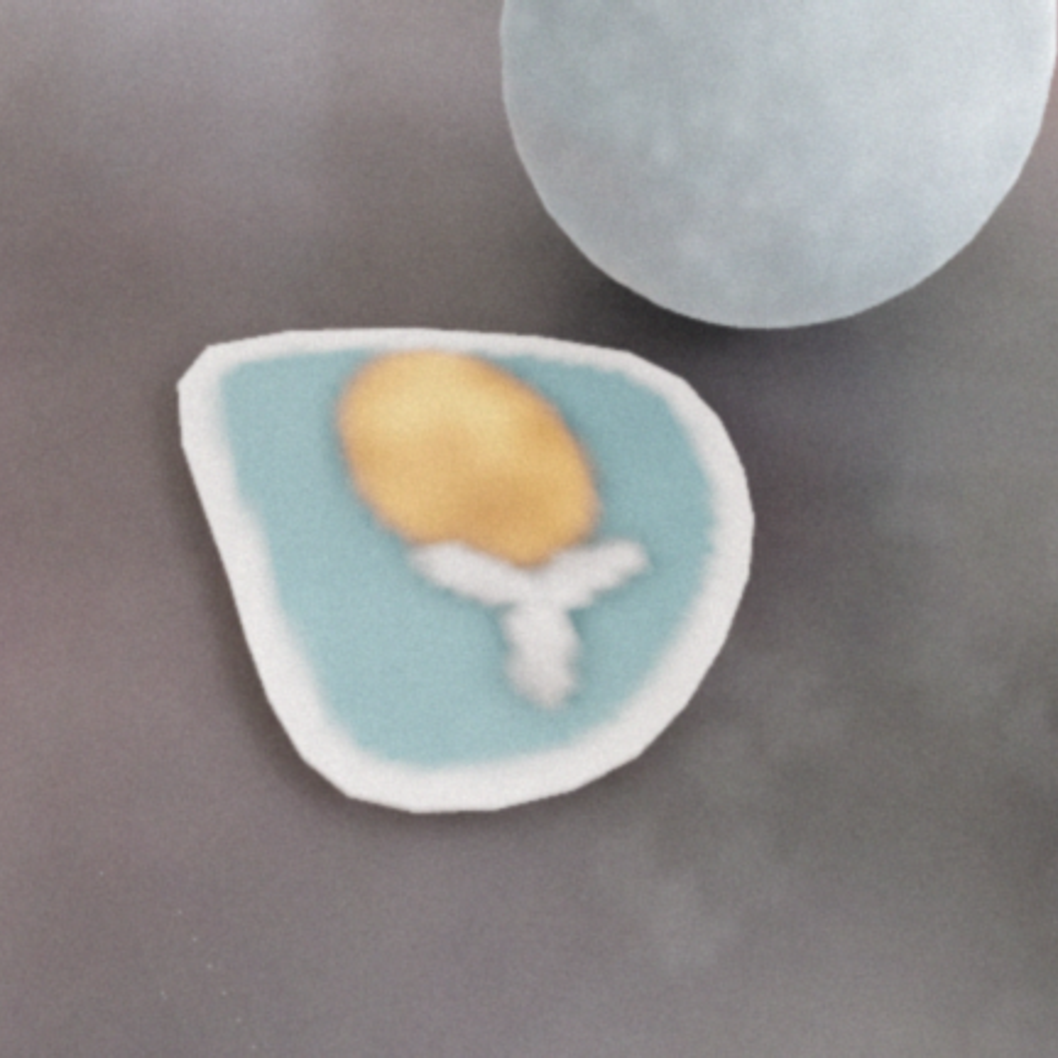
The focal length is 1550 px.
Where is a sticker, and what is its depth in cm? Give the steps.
Location: (495, 591)
Edges: (228, 575), (749, 560)
Size in pixels = √((749 − 228)² + (575 − 560)²) = 521 px
Actual size ≈ 4.7 cm
Distance = focal length × actual size / size in pixels = 1550 × 4.7 / 521 = 14.0 cm
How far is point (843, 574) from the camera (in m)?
0.147
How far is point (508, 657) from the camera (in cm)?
13.3
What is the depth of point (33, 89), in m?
0.198
